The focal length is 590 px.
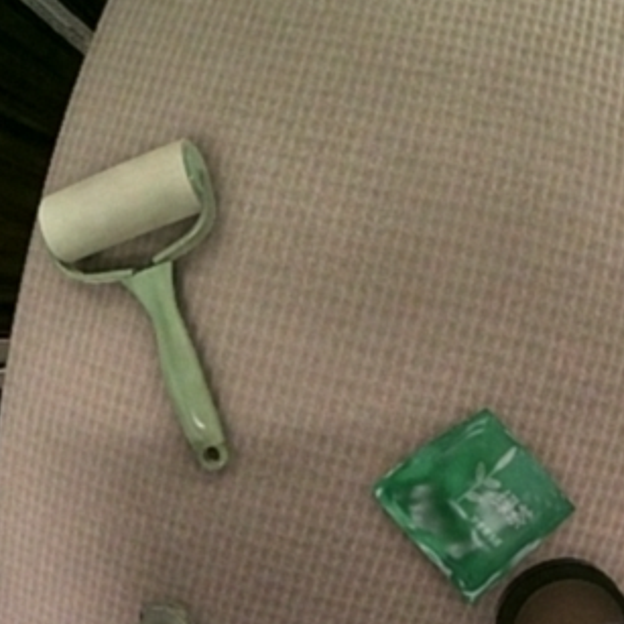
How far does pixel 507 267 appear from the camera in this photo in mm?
328

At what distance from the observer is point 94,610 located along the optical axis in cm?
36.3

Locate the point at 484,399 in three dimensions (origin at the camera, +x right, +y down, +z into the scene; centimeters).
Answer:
(9.8, 5.1, 32.8)

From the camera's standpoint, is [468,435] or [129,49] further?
[129,49]

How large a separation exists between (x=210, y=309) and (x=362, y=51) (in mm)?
185

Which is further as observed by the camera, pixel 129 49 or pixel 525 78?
pixel 129 49

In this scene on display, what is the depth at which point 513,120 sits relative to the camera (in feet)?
1.080

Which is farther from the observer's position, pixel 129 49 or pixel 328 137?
pixel 129 49

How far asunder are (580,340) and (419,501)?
13.2 centimetres

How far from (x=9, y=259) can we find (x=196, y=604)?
53.8cm

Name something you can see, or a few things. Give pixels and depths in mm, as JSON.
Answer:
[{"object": "dark round container", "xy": [574, 590], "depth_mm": 269}, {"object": "green packet", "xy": [474, 537], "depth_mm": 316}, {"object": "artificial flower", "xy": [171, 618], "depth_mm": 343}, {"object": "green lint roller", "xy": [108, 214], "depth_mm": 323}]

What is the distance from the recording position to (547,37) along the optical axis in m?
0.327

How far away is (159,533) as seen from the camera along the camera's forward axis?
35.6 cm

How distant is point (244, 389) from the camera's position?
0.349m

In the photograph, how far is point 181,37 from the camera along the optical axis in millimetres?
364

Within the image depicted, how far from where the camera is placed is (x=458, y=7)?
0.336 m

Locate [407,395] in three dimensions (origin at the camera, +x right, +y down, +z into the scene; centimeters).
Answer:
(5.4, 4.8, 33.5)

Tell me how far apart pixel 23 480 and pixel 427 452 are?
0.905 ft
